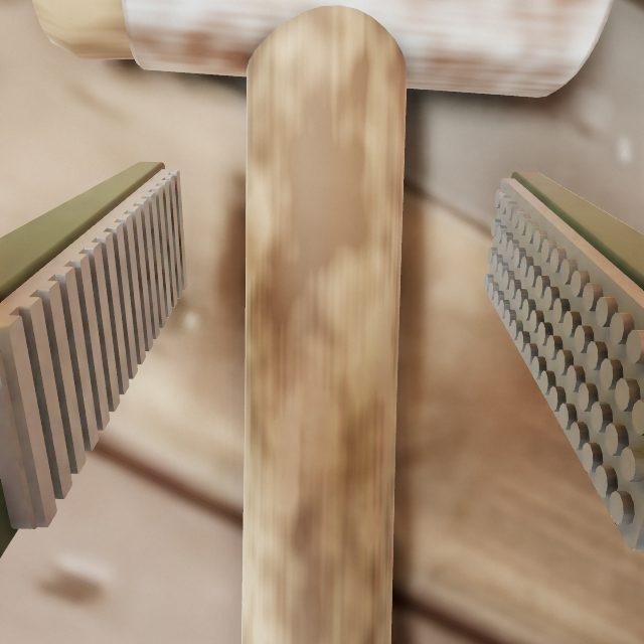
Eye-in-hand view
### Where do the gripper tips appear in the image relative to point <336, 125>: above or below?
In the image, the gripper tips are below point <336, 125>.

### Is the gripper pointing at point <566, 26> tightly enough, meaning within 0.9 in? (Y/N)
N.

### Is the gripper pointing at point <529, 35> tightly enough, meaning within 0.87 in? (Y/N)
N.

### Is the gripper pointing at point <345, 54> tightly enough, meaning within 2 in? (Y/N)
Y.

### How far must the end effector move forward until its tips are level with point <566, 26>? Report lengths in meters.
Looks like 0.018 m.

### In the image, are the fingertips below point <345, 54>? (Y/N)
Y.

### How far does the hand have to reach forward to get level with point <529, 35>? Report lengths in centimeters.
About 1.8 cm, forward only.

